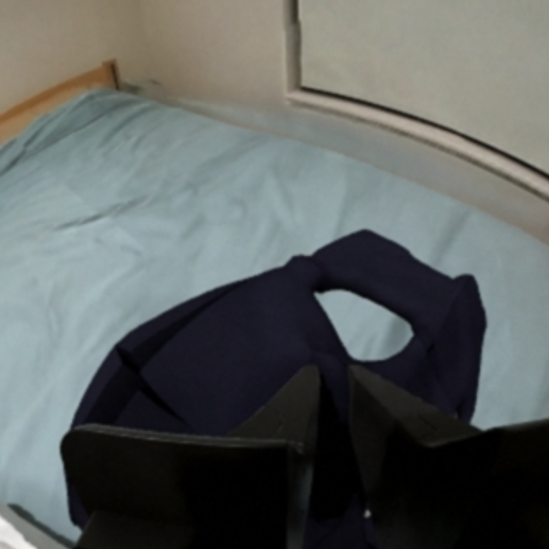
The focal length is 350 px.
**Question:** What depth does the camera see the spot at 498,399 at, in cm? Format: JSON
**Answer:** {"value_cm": 34.1}

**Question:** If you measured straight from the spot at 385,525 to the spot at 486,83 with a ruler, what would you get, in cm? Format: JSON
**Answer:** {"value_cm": 120.4}

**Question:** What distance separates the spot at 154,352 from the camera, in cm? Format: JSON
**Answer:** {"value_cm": 11.9}

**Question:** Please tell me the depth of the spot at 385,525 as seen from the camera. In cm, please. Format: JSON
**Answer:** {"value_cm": 5.8}

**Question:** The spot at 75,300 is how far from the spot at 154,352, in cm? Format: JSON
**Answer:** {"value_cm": 50.4}

